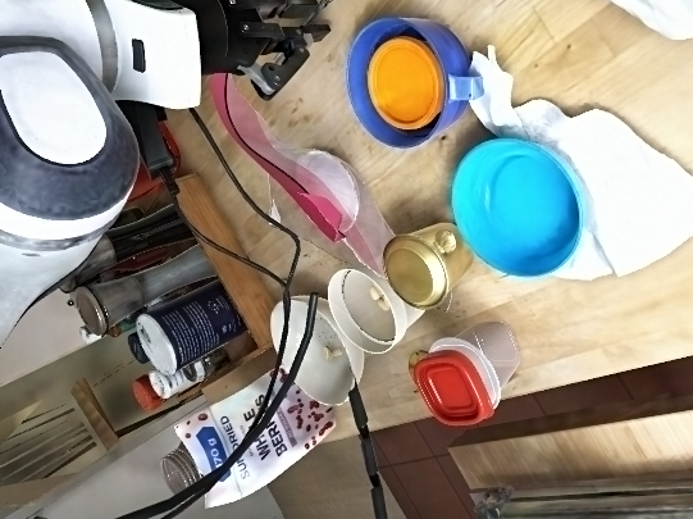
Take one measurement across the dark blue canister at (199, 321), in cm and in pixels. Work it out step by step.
True span ≈ 9.4 cm
Endpoints: (167, 338), (234, 305)
Apparent span = √((234 - 167)² + (338 - 305)²) = 75 px
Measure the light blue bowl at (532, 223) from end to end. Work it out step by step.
True span ≈ 11.0 cm
Endpoints: (503, 272), (530, 142)
Apparent span = √((530 - 503)² + (272 - 142)²) = 133 px
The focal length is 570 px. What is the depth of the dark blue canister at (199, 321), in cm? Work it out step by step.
Depth = focal length · true span / apparent span = 570 · 9.4 / 75 = 71.4 cm
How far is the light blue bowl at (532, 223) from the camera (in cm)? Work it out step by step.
Depth = focal length · true span / apparent span = 570 · 11.0 / 133 = 47.1 cm
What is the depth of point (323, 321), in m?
0.71
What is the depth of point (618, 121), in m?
0.41
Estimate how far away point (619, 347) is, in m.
0.48
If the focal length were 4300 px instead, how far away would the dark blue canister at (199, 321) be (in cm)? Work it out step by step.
Depth = focal length · true span / apparent span = 4300 · 9.4 / 75 = 538.9 cm
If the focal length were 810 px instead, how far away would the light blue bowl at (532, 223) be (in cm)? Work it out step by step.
Depth = focal length · true span / apparent span = 810 · 11.0 / 133 = 67.0 cm
